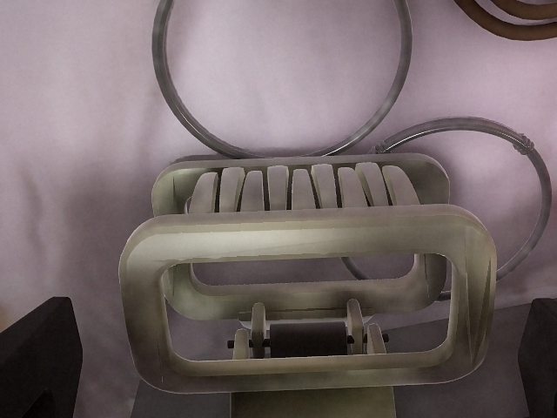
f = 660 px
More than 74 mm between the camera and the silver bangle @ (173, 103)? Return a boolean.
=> true
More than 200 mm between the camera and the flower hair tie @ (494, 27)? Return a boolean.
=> false
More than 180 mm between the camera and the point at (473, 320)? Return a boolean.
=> false
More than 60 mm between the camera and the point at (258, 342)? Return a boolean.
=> true
